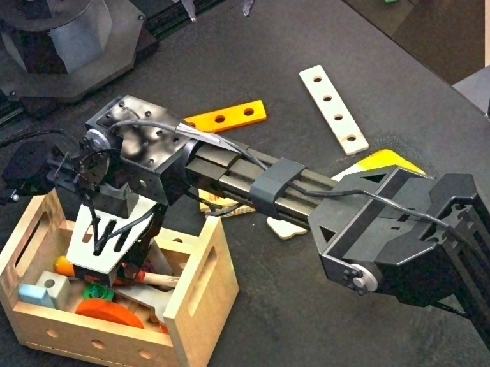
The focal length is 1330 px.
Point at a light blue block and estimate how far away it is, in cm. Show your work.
Location: (37, 297)
Edges: (18, 291), (51, 298)
Apparent size = sqrt((51 - 18)^2 + (298 - 291)^2) = 34 px
Physical size ≈ 3.4 cm
Depth = focal length * physical size / apparent size = 1330 * 3.4 / 34 = 133.0 cm
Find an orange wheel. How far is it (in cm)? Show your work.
Location: (91, 307)
Edges: (79, 304), (137, 317)
Apparent size = sqrt((137 - 79)^2 + (317 - 304)^2) = 59 px
Physical size ≈ 6.2 cm
Depth = focal length * physical size / apparent size = 1330 * 6.2 / 59 = 139.8 cm
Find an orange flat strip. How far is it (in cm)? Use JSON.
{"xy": [230, 116], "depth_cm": 159.3}
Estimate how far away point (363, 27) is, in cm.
167.3
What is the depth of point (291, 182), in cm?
102.8
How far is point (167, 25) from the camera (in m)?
1.710
